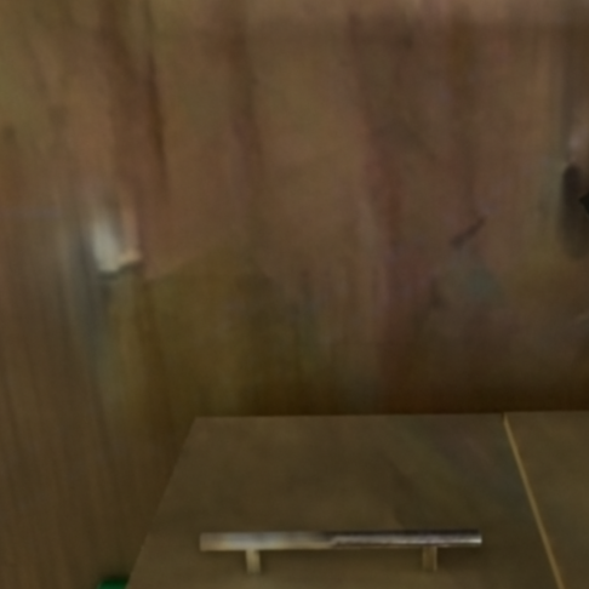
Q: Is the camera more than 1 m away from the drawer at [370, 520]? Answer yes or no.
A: No.
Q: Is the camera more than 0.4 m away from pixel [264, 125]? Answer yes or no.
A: Yes.
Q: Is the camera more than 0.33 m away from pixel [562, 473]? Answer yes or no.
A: Yes.
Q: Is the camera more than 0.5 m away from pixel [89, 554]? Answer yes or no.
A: Yes.
